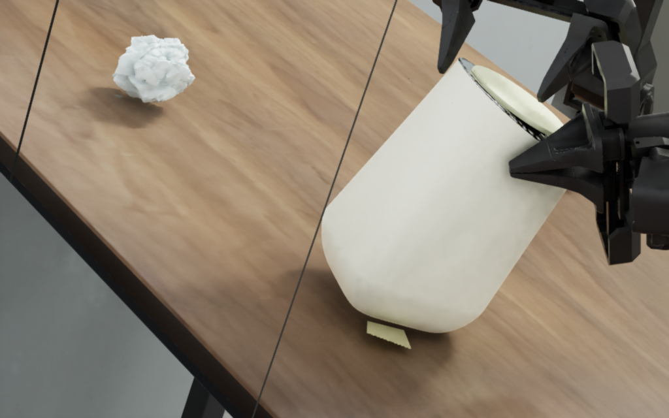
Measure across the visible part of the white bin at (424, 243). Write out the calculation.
True span ~ 22.8 cm
Opposite edges: (359, 310), (542, 104)
Apparent span = sqrt((542 - 359)**2 + (310 - 104)**2) = 276 px
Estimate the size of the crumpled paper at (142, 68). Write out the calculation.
True span ~ 7.2 cm
Opposite edges: (116, 68), (189, 68)
Apparent span = 189 - 116 = 73 px
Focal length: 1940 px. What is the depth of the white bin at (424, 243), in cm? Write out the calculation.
Depth = focal length * true span / apparent span = 1940 * 22.8 / 276 = 160.3 cm
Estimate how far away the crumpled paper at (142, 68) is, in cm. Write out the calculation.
Depth = focal length * true span / apparent span = 1940 * 7.2 / 73 = 191.3 cm
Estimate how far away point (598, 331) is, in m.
1.745
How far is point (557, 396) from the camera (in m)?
1.616
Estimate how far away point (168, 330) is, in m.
1.557
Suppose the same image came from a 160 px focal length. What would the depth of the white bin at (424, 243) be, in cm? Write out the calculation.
Depth = focal length * true span / apparent span = 160 * 22.8 / 276 = 13.2 cm
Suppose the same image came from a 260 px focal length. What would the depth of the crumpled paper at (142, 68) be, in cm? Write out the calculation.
Depth = focal length * true span / apparent span = 260 * 7.2 / 73 = 25.6 cm
